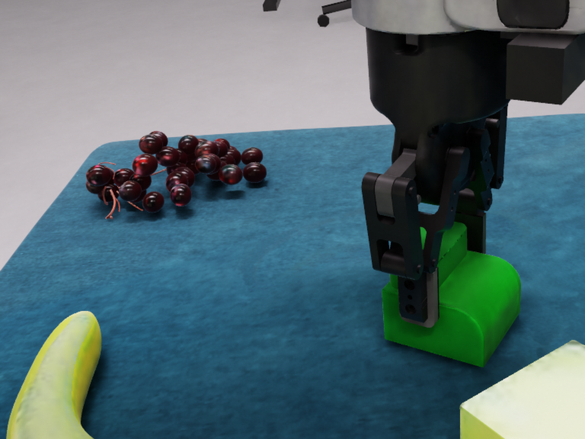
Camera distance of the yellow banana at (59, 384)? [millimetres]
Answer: about 445 mm
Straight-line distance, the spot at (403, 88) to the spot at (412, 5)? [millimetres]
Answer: about 44 mm
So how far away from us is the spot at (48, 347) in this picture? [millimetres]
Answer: about 469 mm
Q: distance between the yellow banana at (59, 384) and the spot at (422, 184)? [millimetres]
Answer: about 220 mm
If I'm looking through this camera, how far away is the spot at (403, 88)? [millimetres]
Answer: about 409 mm
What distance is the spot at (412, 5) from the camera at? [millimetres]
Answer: about 380 mm
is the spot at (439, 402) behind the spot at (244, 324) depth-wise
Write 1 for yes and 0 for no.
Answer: 0
